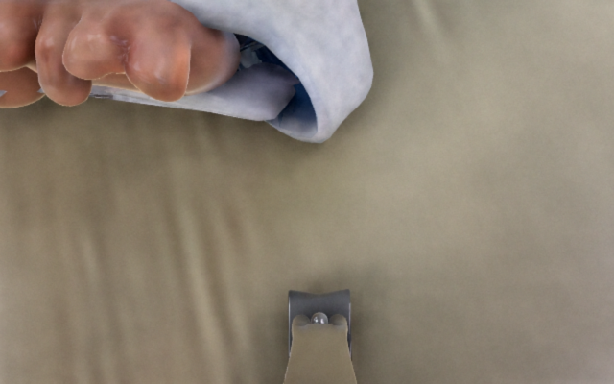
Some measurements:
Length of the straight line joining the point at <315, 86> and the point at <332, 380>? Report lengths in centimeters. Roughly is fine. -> The distance is about 5 centimeters.
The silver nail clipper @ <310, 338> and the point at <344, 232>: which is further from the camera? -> The point at <344, 232> is deeper.
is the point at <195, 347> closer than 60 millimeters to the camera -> no
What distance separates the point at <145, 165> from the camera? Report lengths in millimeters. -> 139 millimeters.
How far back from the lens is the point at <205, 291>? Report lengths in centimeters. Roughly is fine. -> Around 13 centimeters.
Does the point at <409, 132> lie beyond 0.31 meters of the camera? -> no
